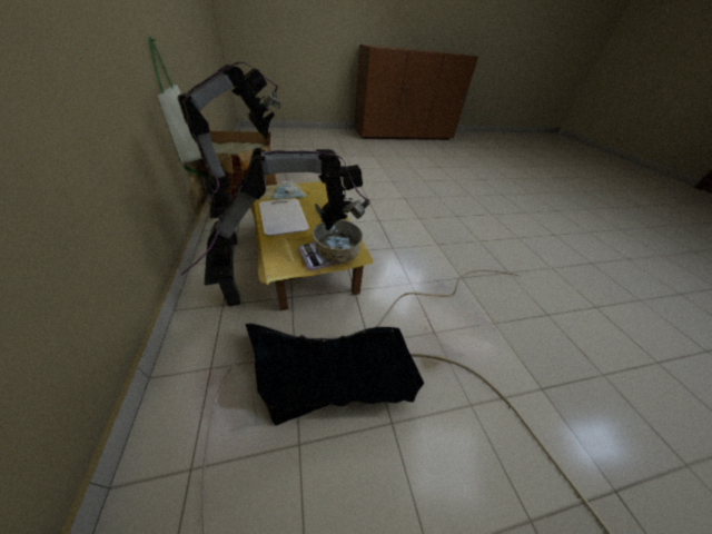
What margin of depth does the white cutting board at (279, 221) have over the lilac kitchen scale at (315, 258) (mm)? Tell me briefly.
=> About 199 millimetres.
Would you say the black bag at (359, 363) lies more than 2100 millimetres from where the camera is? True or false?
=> False.
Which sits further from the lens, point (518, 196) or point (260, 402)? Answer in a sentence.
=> My answer is point (518, 196).
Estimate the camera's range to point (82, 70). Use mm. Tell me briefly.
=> About 750 millimetres.
